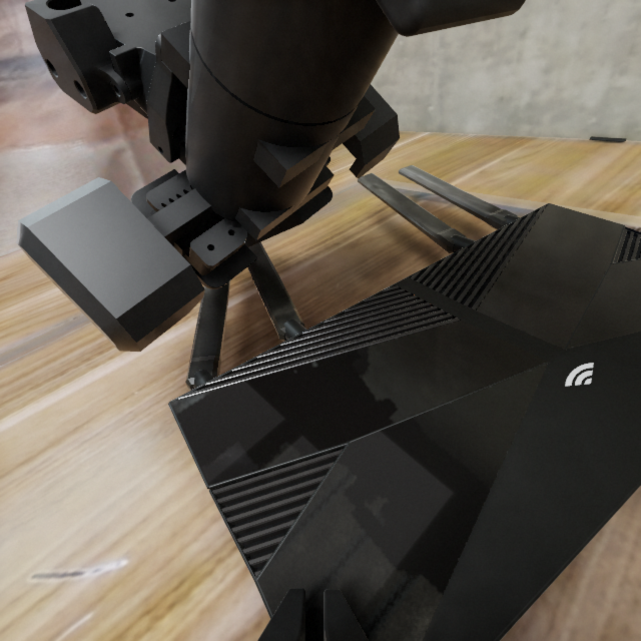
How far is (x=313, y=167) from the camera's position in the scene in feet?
0.478

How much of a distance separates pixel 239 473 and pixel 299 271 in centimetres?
20.1

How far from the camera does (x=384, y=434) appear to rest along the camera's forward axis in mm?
137

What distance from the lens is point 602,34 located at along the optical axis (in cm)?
41.7

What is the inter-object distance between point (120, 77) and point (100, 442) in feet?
0.548

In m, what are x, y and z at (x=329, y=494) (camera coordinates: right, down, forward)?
(0.003, 0.056, 0.126)

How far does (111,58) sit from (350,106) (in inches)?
3.49

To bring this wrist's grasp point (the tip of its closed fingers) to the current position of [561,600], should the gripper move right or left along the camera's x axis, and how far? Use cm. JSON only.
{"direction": "right", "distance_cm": 7.5}

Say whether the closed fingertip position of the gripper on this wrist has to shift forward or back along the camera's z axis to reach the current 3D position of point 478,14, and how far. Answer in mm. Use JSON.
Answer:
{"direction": "back", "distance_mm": 24}

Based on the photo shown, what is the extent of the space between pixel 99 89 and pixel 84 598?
185mm

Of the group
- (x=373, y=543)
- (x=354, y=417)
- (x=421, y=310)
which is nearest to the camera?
(x=373, y=543)

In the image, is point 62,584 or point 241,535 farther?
point 62,584

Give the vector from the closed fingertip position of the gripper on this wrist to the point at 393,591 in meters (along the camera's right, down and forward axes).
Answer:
(0.021, -0.001, 0.005)

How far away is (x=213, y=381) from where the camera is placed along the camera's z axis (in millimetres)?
171

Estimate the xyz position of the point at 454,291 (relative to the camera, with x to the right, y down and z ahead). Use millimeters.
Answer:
(67, -14, 196)

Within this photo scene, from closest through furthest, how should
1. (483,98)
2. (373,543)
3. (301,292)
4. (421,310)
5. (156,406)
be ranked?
(373,543), (421,310), (156,406), (301,292), (483,98)

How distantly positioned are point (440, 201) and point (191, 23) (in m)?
0.315

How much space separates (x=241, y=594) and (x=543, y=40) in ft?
1.991

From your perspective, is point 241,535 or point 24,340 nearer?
point 241,535

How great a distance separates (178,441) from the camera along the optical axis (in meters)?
0.193

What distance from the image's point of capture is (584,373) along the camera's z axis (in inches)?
5.67

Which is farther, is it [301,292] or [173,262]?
[301,292]

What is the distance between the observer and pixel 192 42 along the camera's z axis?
113 mm

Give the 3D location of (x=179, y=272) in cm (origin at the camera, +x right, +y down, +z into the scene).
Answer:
(-5.4, -1.8, 14.9)

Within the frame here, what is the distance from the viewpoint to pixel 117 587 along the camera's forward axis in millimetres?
142

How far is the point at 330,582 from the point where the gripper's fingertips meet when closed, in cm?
1.0

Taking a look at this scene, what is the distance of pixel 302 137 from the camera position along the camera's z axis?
12.3 cm
